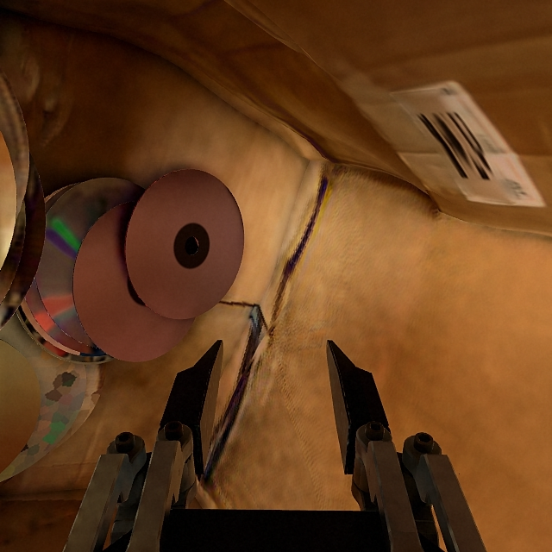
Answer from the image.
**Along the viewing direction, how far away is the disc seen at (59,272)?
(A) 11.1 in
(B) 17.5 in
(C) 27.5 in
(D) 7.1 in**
A

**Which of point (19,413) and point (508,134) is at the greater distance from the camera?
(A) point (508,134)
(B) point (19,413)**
B

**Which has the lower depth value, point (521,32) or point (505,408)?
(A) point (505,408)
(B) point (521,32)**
B

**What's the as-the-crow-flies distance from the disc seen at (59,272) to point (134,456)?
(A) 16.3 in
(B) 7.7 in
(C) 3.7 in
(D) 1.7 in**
B

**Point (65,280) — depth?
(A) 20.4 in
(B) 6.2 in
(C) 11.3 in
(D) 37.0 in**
C

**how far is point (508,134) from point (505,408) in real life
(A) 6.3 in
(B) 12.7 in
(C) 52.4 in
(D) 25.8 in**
A

